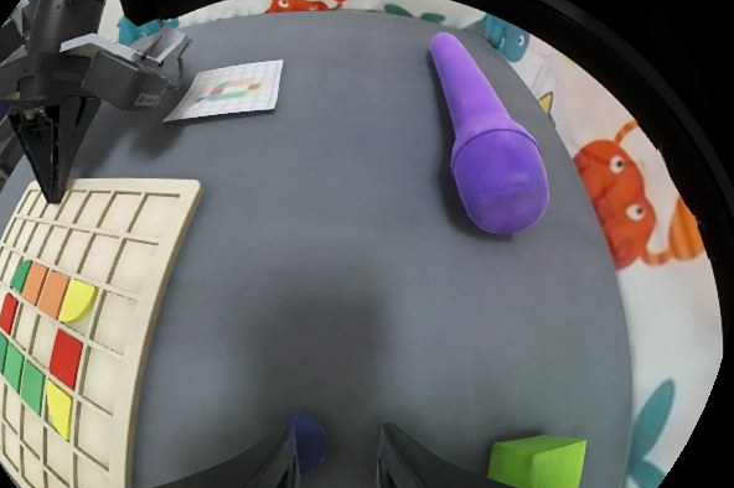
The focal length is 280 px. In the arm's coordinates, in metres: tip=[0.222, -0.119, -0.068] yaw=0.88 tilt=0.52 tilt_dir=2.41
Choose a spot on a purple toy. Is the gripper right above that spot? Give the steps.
Purple toy: at (515, 187)
Spot straight below the gripper: (335, 433)
Gap right in the picture: about 0.070 m
Gap up in the picture: about 0.085 m
Picture right, in the arm's axes = (cos(yaw), sin(yaw)) = (cos(0.88), sin(0.88)) = (0.637, 0.771)
Picture up, in the arm's axes = (-sin(yaw), cos(yaw)) = (-0.771, 0.637)
Move = gap right * picture right + gap up * picture up = 0.070 * (0.637, 0.771) + 0.085 * (-0.771, 0.637) = (-0.021, 0.108) m
Goal = tip + move = (0.222, -0.119) + (-0.021, 0.108) = (0.201, -0.011) m
Length of the move = sqrt((-0.021)^2 + 0.108^2) = 0.110 m
Lined up (within 0.02 m)? 0.110 >= 0.02, so no
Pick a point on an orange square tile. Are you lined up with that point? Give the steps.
Orange square tile: at (56, 294)
Spot straight below the gripper: (335, 433)
Gap right in the picture: about -0.157 m
Gap up in the picture: about 0.043 m
Picture right, in the arm's axes = (cos(yaw), sin(yaw)) = (cos(0.88), sin(0.88)) = (0.637, 0.771)
Picture up, in the arm's axes = (-sin(yaw), cos(yaw)) = (-0.771, 0.637)
Move = gap right * picture right + gap up * picture up = -0.157 * (0.637, 0.771) + 0.043 * (-0.771, 0.637) = (-0.133, -0.094) m
Goal = tip + move = (0.222, -0.119) + (-0.133, -0.094) = (0.089, -0.213) m
Length of the move = sqrt((-0.133)^2 + (-0.094)^2) = 0.163 m
Lined up (within 0.02 m)? 0.163 >= 0.02, so no
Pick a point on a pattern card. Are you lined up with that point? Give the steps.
Pattern card: at (253, 84)
Spot straight below the gripper: (335, 433)
Gap right in the picture: about -0.065 m
Gap up in the picture: about 0.220 m
Picture right, in the arm's axes = (cos(yaw), sin(yaw)) = (cos(0.88), sin(0.88)) = (0.637, 0.771)
Picture up, in the arm's axes = (-sin(yaw), cos(yaw)) = (-0.771, 0.637)
Move = gap right * picture right + gap up * picture up = -0.065 * (0.637, 0.771) + 0.220 * (-0.771, 0.637) = (-0.211, 0.090) m
Goal = tip + move = (0.222, -0.119) + (-0.211, 0.090) = (0.011, -0.029) m
Length of the move = sqrt((-0.211)^2 + 0.090^2) = 0.229 m
Lined up (within 0.02 m)? 0.229 >= 0.02, so no
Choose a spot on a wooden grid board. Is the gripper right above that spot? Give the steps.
Wooden grid board: at (128, 243)
Spot straight below the gripper: (335, 433)
Gap right in the picture: about -0.110 m
Gap up in the picture: about 0.078 m
Picture right, in the arm's axes = (cos(yaw), sin(yaw)) = (cos(0.88), sin(0.88)) = (0.637, 0.771)
Picture up, in the arm's axes = (-sin(yaw), cos(yaw)) = (-0.771, 0.637)
Move = gap right * picture right + gap up * picture up = -0.110 * (0.637, 0.771) + 0.078 * (-0.771, 0.637) = (-0.130, -0.035) m
Goal = tip + move = (0.222, -0.119) + (-0.130, -0.035) = (0.092, -0.154) m
Length of the move = sqrt((-0.130)^2 + (-0.035)^2) = 0.135 m
Lined up (within 0.02 m)? 0.135 >= 0.02, so no
